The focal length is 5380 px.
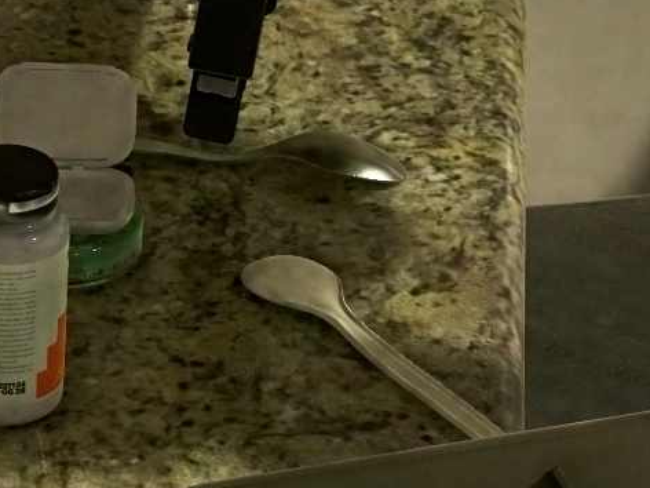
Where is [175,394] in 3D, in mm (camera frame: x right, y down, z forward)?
(-60, 60, 2158)

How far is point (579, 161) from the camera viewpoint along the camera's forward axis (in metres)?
3.213

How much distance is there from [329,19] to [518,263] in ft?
0.695

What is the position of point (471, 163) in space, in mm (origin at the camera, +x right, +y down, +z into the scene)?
(63, -35, 2332)

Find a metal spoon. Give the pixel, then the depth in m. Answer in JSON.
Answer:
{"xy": [380, 164], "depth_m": 2.306}

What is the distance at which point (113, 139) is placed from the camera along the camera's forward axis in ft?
7.390

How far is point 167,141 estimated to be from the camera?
7.654 feet

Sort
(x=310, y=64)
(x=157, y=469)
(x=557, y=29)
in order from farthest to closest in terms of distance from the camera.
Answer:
(x=557, y=29) > (x=310, y=64) > (x=157, y=469)

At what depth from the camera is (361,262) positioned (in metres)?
2.255

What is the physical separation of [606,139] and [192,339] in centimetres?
103.8

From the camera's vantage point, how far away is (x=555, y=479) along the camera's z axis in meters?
1.496

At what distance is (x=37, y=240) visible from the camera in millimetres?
2091

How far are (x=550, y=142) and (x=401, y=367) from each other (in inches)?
40.77

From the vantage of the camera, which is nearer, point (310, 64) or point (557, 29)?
point (310, 64)

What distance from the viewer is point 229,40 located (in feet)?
7.275

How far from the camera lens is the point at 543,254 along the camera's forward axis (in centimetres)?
290.9

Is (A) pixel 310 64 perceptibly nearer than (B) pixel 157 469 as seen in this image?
No

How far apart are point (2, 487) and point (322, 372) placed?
15.7cm
